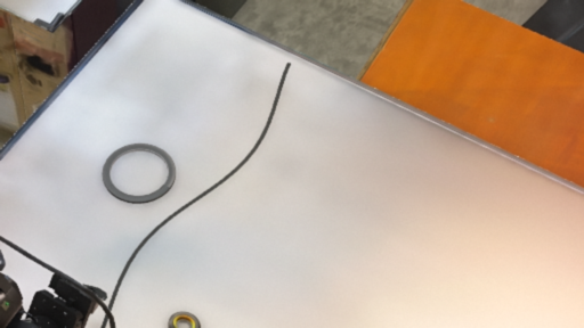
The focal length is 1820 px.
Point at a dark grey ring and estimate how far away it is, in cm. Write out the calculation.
Location: (107, 171)
Opposite edges: (101, 173), (175, 173)
Size in pixels = 175 - 101 = 74 px
True size: about 9.7 cm
Depth = focal length * true size / size in pixels = 1820 * 9.7 / 74 = 238.6 cm
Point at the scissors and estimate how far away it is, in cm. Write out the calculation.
Location: (171, 320)
Opposite edges: (168, 319), (198, 319)
Size in pixels = 198 - 168 = 30 px
True size: about 3.7 cm
Depth = focal length * true size / size in pixels = 1820 * 3.7 / 30 = 224.5 cm
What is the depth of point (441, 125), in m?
2.47
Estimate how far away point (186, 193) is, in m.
2.39
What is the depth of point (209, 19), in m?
2.58
